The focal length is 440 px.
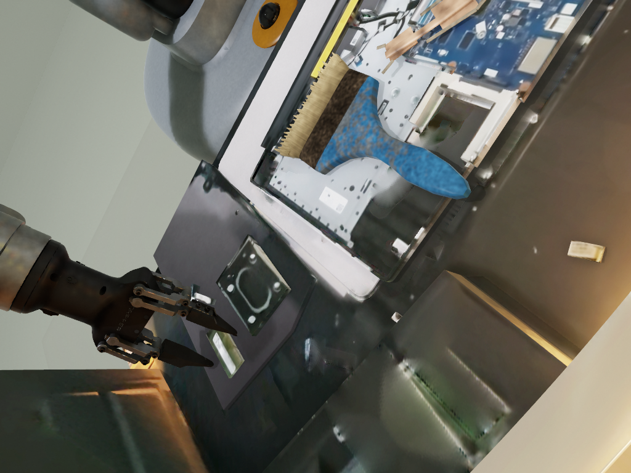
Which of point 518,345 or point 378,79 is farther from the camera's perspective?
point 378,79

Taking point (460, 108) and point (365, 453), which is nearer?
point (365, 453)

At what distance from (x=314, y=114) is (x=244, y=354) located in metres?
0.261

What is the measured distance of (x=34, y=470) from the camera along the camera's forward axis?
37.2cm

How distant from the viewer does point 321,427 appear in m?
0.346

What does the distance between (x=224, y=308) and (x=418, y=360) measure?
26.4 centimetres

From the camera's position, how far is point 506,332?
0.909 ft

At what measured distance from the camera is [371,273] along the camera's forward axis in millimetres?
392

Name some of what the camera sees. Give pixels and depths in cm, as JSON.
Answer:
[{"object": "blue handled brush", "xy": [352, 111], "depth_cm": 42.3}, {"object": "hard drive", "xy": [238, 284], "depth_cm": 49.1}, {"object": "copper heatsink", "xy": [450, 16], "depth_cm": 37.9}, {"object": "green ram module", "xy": [222, 340], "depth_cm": 49.1}, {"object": "small cream connector", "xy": [583, 250], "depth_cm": 28.8}]

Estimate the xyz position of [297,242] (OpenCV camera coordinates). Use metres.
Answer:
(-0.018, 0.007, 0.459)

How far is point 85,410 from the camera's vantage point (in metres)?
0.456

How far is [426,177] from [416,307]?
105mm

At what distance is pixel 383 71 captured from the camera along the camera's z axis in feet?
1.355

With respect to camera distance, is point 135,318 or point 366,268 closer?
point 366,268

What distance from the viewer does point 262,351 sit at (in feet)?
1.489

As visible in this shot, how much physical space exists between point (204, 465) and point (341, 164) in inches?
13.62

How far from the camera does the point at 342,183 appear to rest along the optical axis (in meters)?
0.431

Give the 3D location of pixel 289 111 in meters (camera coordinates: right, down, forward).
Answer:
(-0.028, -0.137, 0.489)
